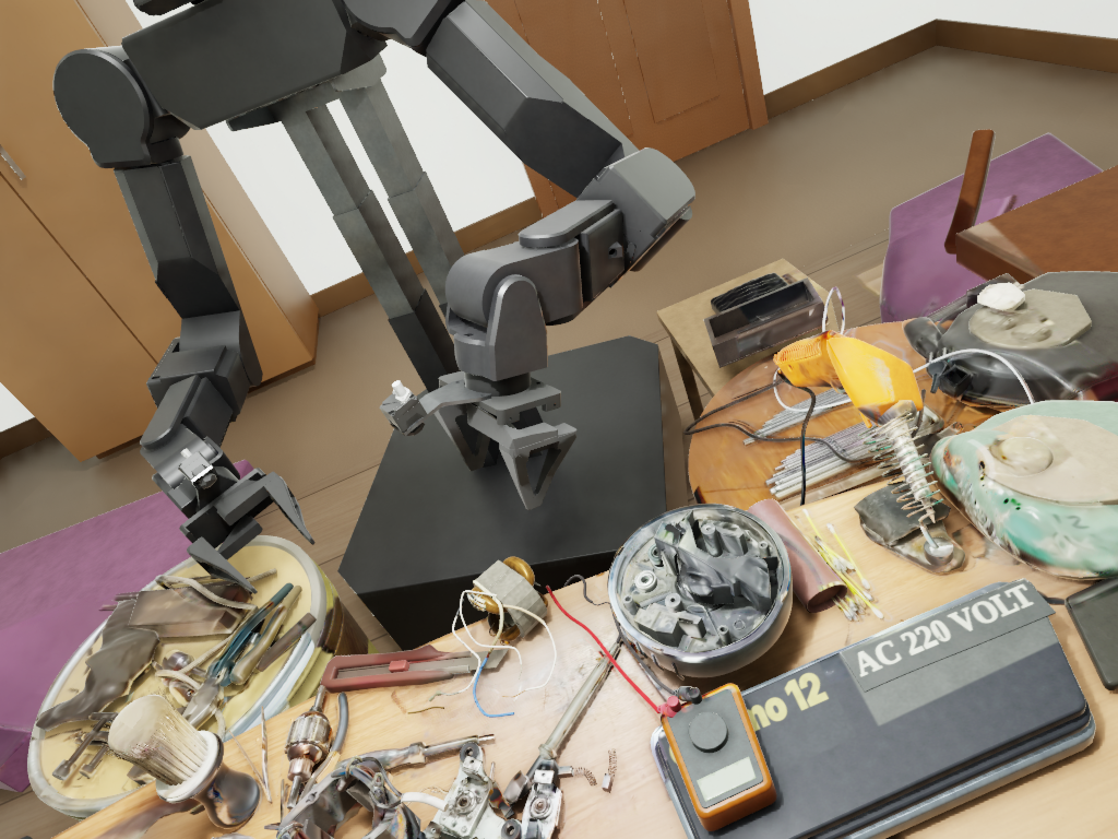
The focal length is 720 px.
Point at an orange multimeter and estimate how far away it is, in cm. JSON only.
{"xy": [735, 779], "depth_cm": 45.6}
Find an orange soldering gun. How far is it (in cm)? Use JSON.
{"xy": [891, 379], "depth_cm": 56.1}
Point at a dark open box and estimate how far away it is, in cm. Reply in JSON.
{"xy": [793, 319], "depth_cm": 105.5}
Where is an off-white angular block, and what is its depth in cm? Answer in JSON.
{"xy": [990, 295], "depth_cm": 89.6}
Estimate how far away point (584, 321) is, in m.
2.181
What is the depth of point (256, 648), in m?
0.862
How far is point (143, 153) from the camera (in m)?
0.889
